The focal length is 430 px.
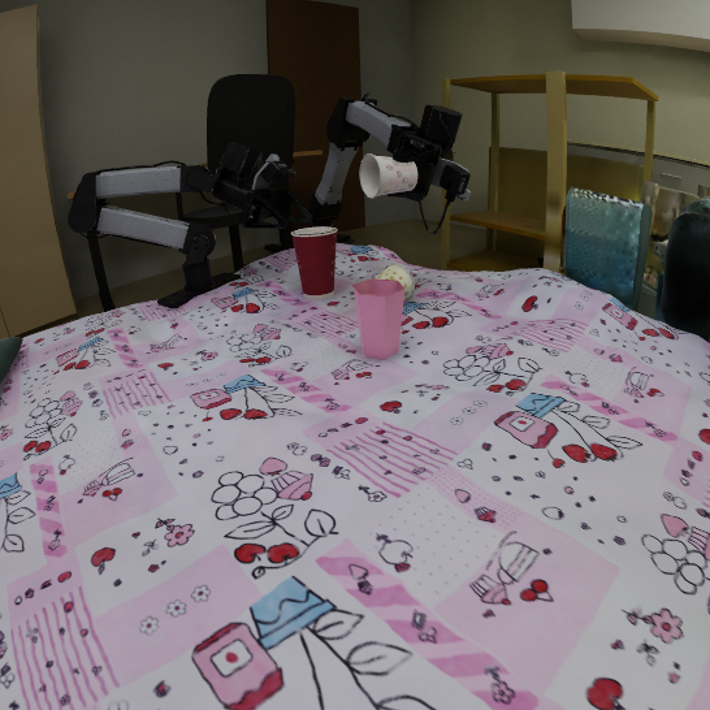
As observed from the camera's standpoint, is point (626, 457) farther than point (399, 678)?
Yes

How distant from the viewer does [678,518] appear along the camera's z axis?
28.3 cm

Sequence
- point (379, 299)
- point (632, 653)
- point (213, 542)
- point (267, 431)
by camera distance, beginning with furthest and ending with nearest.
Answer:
point (379, 299), point (267, 431), point (213, 542), point (632, 653)

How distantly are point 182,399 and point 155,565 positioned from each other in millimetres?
261

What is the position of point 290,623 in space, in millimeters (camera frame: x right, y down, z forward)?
(-42, 168, 230)

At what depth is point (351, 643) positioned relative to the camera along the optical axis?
0.707 ft

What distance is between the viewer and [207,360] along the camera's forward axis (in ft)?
2.063

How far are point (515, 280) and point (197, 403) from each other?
1.917ft

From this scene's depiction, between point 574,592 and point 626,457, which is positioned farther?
point 626,457

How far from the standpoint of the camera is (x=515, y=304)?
68.0 centimetres

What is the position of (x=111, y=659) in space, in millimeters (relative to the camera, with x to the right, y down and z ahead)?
(-164, 197, 199)

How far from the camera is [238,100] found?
157.2 centimetres

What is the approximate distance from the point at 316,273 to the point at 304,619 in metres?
0.647

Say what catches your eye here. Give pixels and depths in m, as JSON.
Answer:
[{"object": "pink hexagonal cup", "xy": [379, 312], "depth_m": 0.551}, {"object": "red ripple paper cup", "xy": [321, 275], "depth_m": 0.798}, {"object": "pink print paper cup", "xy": [393, 181], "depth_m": 0.613}]

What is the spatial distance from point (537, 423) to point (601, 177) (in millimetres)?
2152

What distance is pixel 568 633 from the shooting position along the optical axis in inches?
8.13

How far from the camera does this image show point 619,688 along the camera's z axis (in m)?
0.167

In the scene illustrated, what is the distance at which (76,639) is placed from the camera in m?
0.208
